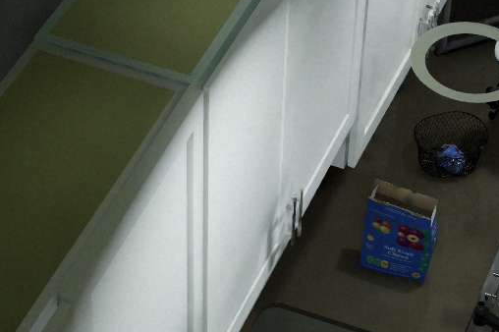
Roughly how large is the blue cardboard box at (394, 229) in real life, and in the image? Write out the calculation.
Actual size ≈ 18.3 cm
Edges: (365, 222), (437, 240)
Size in pixels = √((437 − 365)² + (240 − 222)²) = 74 px
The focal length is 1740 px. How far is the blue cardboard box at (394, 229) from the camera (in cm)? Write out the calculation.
Distance = focal length × actual size ÷ size in pixels = 1740 × 18.3 ÷ 74 = 430.3 cm
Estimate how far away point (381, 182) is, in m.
4.25
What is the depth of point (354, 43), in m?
3.69
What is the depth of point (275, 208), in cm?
345.3
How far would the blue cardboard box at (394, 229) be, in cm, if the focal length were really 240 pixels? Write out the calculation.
Distance = focal length × actual size ÷ size in pixels = 240 × 18.3 ÷ 74 = 59.4 cm
